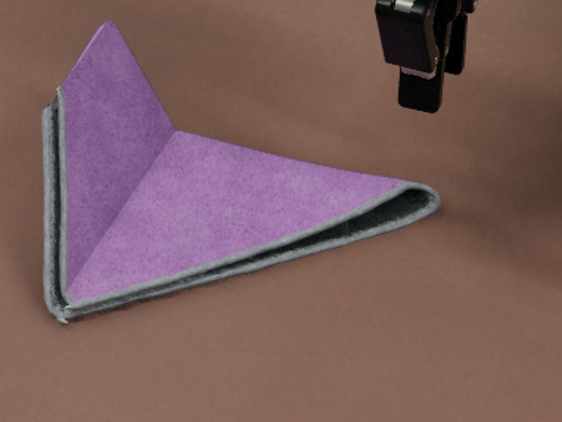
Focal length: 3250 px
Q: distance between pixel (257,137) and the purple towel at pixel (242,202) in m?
0.08 m or so.
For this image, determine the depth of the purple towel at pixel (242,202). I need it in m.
The depth is 1.84 m.
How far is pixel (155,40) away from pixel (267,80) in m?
That's roughly 0.08 m.
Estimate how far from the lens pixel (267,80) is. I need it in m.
It's 1.95 m away.
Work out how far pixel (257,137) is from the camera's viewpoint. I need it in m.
Maybe 1.90 m.
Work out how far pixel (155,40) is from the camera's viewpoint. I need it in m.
1.97 m or so.
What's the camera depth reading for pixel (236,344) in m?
Somewhere near 1.76 m.
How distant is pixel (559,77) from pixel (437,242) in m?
About 0.17 m.
